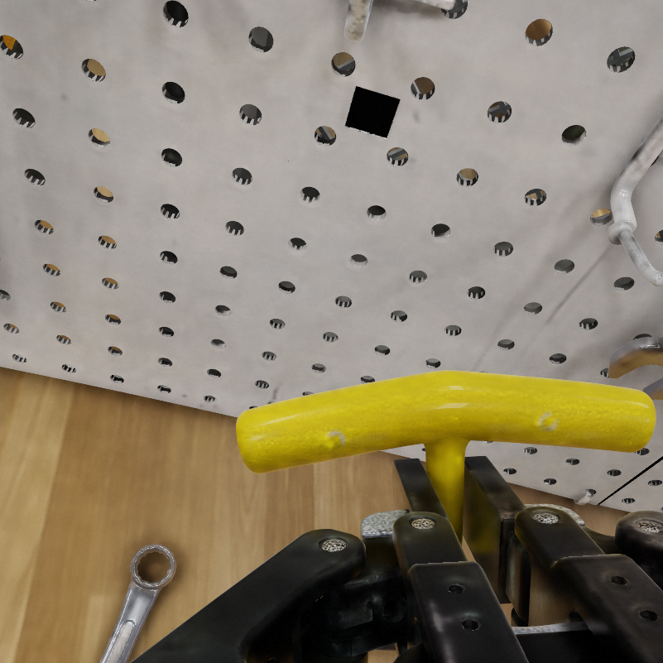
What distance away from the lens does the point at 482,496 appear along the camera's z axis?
0.487 ft

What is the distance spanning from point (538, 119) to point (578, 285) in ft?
0.25

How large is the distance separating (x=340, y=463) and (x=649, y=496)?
18.2 cm

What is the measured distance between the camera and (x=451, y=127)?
0.695ft

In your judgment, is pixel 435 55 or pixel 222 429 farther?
pixel 222 429

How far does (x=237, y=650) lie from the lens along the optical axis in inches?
3.46

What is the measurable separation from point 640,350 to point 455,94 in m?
0.12

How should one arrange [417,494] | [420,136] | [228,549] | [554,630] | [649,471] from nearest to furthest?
[554,630]
[417,494]
[420,136]
[228,549]
[649,471]

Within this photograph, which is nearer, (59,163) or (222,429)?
(59,163)

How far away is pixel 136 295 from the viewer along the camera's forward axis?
294mm

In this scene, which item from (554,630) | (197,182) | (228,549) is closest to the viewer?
(554,630)

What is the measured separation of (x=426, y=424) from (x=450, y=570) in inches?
2.20

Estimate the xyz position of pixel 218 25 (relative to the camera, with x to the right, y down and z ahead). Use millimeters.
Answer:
(-33, -89, 197)

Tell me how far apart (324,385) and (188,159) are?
0.451 ft

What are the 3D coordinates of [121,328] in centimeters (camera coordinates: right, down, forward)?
(-10.1, -0.1, 31.3)

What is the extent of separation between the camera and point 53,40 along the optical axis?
0.21 m

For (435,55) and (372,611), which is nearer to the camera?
(372,611)

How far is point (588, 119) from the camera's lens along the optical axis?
203mm

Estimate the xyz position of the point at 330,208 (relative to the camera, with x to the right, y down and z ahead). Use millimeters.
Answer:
(0, -45, 243)

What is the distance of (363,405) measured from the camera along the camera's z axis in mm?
152

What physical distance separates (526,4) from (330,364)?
0.584 feet

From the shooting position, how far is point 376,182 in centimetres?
23.2

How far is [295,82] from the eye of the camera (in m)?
0.21
